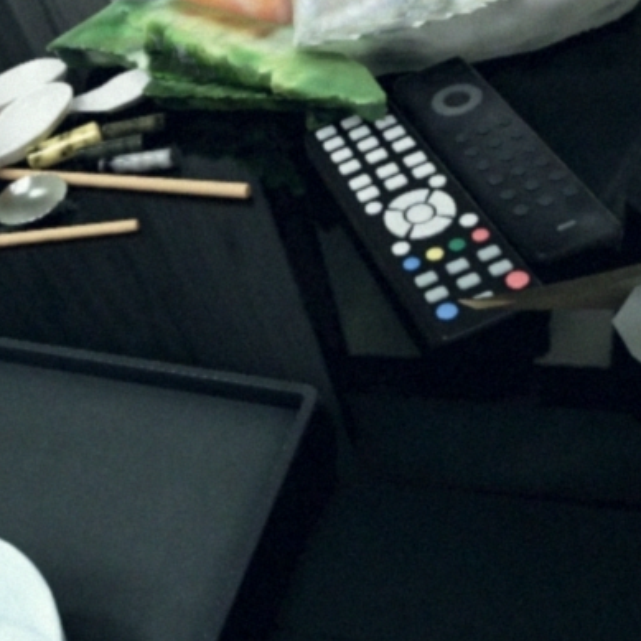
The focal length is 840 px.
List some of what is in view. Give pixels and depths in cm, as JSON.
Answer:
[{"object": "plain black remote control", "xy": [501, 190], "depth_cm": 38.6}, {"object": "battery", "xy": [154, 163], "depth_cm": 47.3}, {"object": "wooden chopstick", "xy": [96, 180], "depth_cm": 47.6}]

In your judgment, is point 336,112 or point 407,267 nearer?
point 407,267

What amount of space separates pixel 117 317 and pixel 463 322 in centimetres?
16.9

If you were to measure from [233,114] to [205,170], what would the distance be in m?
0.050

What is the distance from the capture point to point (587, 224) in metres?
0.361

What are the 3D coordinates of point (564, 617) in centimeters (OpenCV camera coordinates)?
(7.7, 9.4, 26.7)

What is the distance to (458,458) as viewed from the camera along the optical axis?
0.314 m

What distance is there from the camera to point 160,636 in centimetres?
28.0

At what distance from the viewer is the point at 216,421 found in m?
0.340

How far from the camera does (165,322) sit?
1.296ft

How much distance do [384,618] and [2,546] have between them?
129mm

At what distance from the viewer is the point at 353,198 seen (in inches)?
15.65

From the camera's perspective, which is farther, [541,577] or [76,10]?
[76,10]

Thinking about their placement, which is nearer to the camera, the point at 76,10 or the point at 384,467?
the point at 384,467

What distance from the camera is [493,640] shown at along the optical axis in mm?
266

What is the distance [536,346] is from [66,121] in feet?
1.131

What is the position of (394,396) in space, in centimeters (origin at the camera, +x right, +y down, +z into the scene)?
(2.9, 3.1, 33.9)

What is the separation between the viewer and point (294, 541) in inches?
11.93
